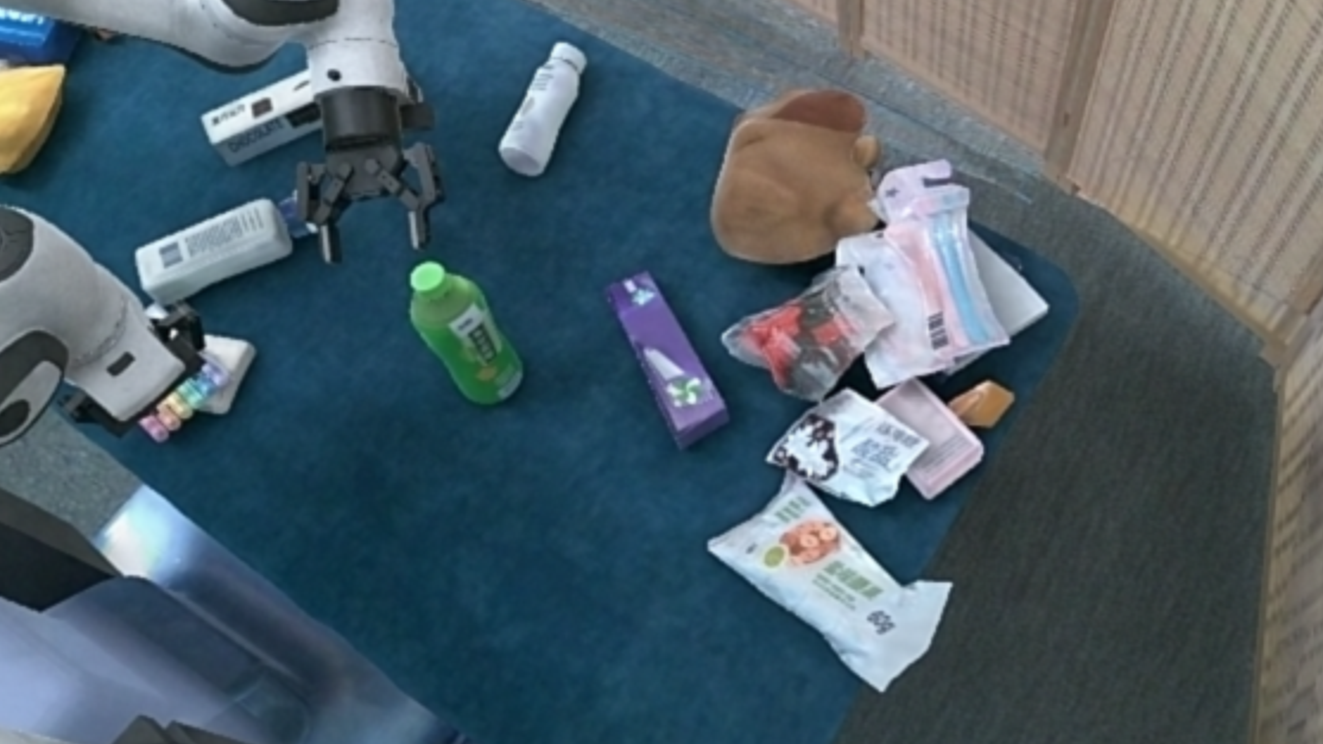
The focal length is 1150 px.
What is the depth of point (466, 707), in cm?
104.2
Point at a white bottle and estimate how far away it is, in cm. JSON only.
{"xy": [238, 253], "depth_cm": 125.9}
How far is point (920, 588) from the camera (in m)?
1.052
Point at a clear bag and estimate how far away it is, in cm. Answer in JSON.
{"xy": [839, 307], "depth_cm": 110.2}
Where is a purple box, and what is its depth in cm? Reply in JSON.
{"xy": [649, 314], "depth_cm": 118.2}
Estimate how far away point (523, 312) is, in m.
1.237
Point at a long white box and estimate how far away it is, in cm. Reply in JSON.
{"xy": [243, 141], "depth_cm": 134.9}
